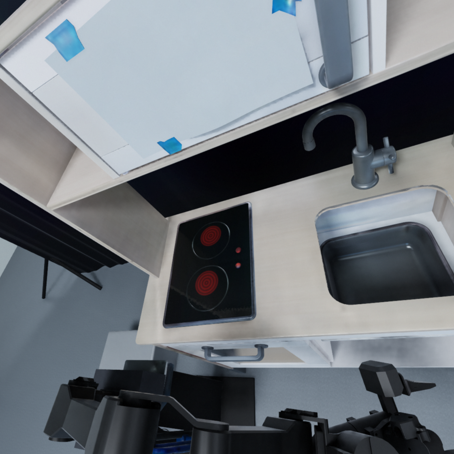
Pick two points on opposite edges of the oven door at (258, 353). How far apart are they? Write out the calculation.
Real size ≈ 32.3 cm
Edges: (189, 353), (321, 353)
Size in pixels = 321 − 189 = 132 px
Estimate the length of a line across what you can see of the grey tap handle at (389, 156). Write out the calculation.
Real size ≈ 6.8 cm
Edges: (385, 136), (393, 173)
Size in pixels = √((393 − 385)² + (173 − 136)²) = 38 px
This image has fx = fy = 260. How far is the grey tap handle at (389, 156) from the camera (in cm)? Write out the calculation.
Distance = focal length × real size ÷ size in pixels = 260 × 6.8 ÷ 38 = 46.5 cm
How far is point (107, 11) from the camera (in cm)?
21.1
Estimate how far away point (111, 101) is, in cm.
27.5
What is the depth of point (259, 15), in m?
0.21
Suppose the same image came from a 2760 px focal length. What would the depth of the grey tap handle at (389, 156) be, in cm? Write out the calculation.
Distance = focal length × real size ÷ size in pixels = 2760 × 6.8 ÷ 38 = 493.9 cm
